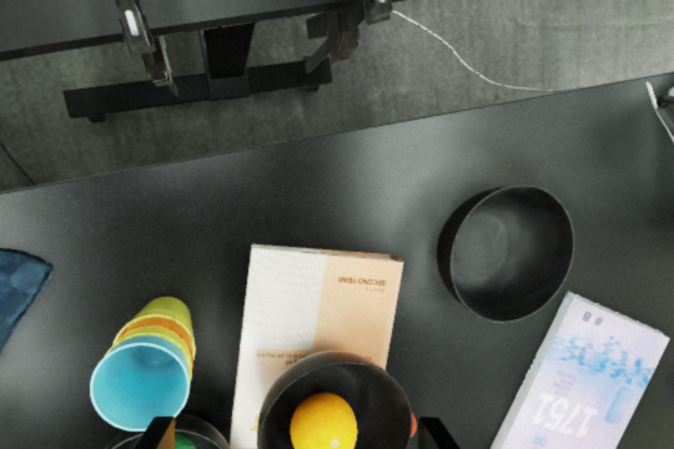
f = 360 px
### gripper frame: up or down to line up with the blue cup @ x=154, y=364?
Shift down.

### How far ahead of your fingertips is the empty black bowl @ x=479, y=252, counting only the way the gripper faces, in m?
0.351 metres forward.

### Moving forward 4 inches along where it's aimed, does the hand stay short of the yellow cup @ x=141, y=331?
yes

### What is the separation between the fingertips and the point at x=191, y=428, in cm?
Roughly 31.5 centimetres.

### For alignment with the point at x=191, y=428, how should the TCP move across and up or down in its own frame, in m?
The in-plane displacement from the gripper axis to the point at x=191, y=428 amounts to 0.108 metres left and 0.160 metres down.

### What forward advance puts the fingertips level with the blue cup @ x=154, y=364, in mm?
230 millimetres forward.

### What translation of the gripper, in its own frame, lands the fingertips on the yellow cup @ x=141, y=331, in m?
You'd move 0.129 metres left, 0.024 metres down and 0.171 metres forward.

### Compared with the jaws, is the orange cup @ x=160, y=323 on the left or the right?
My answer: left.

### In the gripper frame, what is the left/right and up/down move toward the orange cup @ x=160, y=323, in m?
The in-plane displacement from the gripper axis to the orange cup @ x=160, y=323 amounts to 0.120 metres left and 0.024 metres down.

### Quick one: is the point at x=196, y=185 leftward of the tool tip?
yes

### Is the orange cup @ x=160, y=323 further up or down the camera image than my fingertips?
The orange cup @ x=160, y=323 is further up in the camera image.

